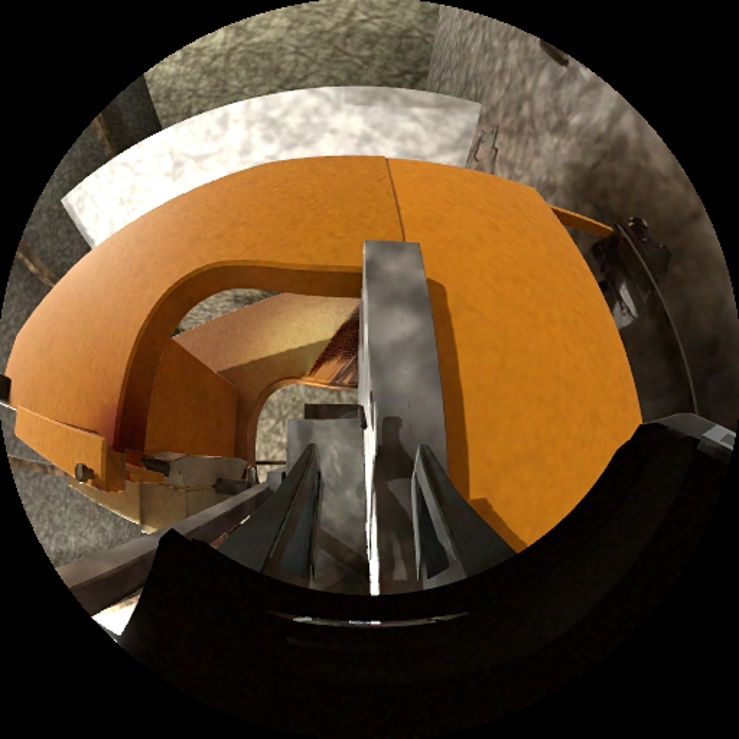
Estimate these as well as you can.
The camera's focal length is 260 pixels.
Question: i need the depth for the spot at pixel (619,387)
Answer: 21.8 cm

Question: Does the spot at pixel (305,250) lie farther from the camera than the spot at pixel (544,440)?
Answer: Yes

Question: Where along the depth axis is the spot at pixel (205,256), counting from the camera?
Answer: 24.6 cm

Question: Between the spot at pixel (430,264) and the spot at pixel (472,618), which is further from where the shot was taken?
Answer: The spot at pixel (430,264)

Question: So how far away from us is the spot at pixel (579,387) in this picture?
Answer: 21.4 cm

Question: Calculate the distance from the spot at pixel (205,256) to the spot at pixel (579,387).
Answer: 45.7 cm

